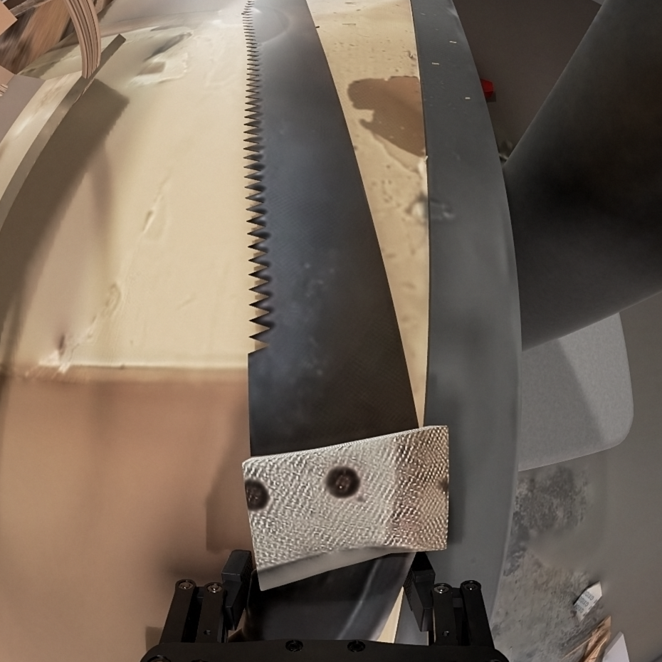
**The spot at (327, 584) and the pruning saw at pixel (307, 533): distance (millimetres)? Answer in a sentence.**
The 3D distance between the spot at (327, 584) and the pruning saw at pixel (307, 533) comes to 20 mm.

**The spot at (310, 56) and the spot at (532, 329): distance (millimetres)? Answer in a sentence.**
The 3D distance between the spot at (310, 56) and the spot at (532, 329) comes to 290 mm.

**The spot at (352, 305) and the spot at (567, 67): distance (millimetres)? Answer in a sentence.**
The 3D distance between the spot at (352, 305) and the spot at (567, 67) comes to 204 mm.

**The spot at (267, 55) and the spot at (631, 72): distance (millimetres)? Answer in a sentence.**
The 3D distance between the spot at (267, 55) and the spot at (631, 72) comes to 219 mm.

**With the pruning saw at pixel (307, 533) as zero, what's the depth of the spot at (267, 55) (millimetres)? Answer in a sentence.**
The front-to-back separation from the pruning saw at pixel (307, 533) back to the spot at (267, 55) is 85 mm.

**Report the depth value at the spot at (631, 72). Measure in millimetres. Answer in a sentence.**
The spot at (631, 72) sits 91 mm from the camera.

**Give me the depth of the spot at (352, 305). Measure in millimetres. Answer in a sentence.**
Measured from the camera, the spot at (352, 305) is 144 mm away.

